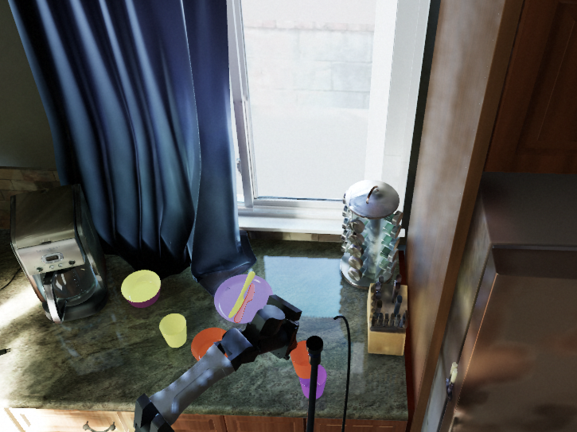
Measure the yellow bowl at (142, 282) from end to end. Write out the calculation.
Real size ≈ 11.9 cm
Edges: (121, 292), (159, 280)
Size in pixels = √((159 − 121)² + (292 − 280)²) = 40 px
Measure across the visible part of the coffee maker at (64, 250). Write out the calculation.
Real size ≈ 24.2 cm
Edges: (20, 266), (98, 239)
Size in pixels = √((98 − 20)² + (266 − 239)²) = 83 px
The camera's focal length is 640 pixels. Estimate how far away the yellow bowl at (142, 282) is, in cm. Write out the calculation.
Distance = focal length × real size / size in pixels = 640 × 11.9 / 40 = 190.4 cm
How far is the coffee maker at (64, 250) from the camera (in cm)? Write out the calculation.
Distance = focal length × real size / size in pixels = 640 × 24.2 / 83 = 186.6 cm
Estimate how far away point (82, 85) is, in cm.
172.1
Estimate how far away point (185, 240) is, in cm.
207.7
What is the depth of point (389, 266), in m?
2.055
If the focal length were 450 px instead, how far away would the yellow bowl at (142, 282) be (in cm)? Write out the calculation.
Distance = focal length × real size / size in pixels = 450 × 11.9 / 40 = 133.9 cm
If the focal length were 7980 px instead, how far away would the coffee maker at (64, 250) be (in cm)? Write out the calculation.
Distance = focal length × real size / size in pixels = 7980 × 24.2 / 83 = 2326.7 cm
